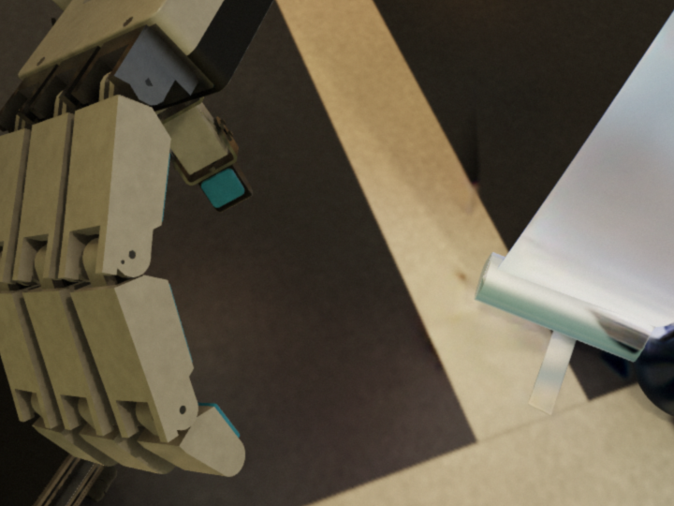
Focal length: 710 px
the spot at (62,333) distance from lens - 259 millimetres.
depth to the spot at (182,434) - 251 millimetres.
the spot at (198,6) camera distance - 261 millimetres.
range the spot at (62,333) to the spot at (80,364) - 13 millimetres.
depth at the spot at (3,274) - 270 millimetres.
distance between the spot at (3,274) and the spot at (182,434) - 93 millimetres.
